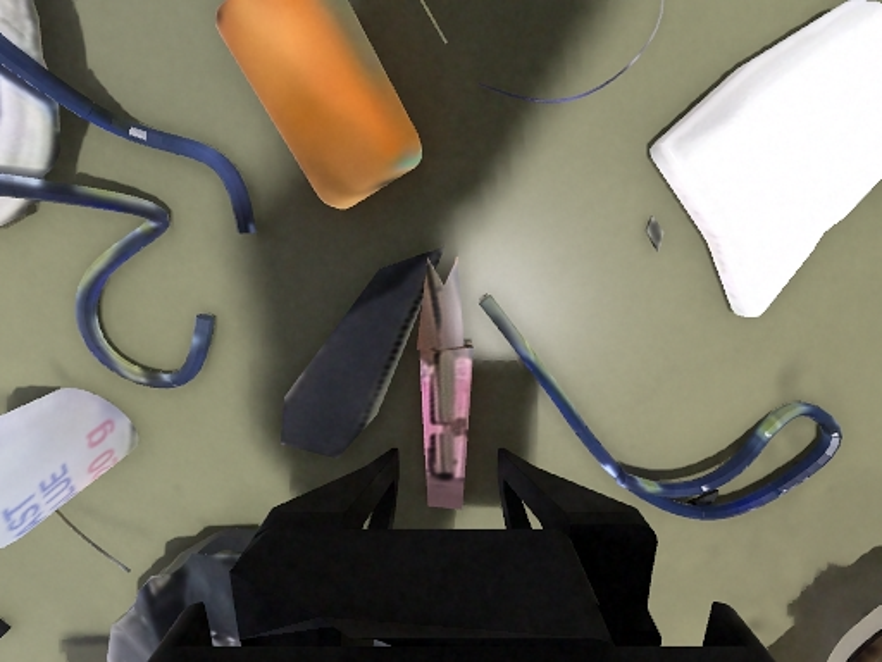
Operator: What's the actual width across the dark grey strip at (335,371)?
Robot: About 3.1 centimetres.
Operator: Estimate how far from the lens the orange block at (345,112) is.
Robot: About 10.8 centimetres.
Operator: how big is the dark grey strip at (335,371) lengthwise
Robot: About 10.9 centimetres.
Operator: Which of the white sheet at (801,123) and the blue shoelace at (724,511) is the camera farther from?
Robot: The blue shoelace.
